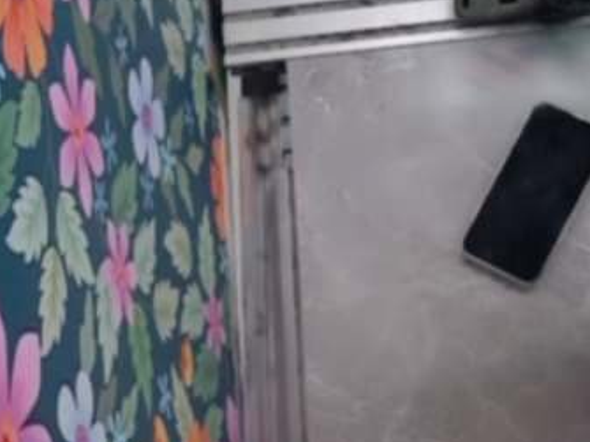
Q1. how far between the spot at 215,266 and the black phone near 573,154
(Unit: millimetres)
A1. 318

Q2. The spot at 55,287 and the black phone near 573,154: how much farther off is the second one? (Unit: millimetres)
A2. 335

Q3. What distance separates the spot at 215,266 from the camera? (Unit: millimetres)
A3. 1139

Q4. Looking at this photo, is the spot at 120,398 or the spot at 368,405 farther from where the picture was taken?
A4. spot at 368,405

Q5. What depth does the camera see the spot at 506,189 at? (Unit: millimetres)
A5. 1086

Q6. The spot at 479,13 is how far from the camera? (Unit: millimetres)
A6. 1117

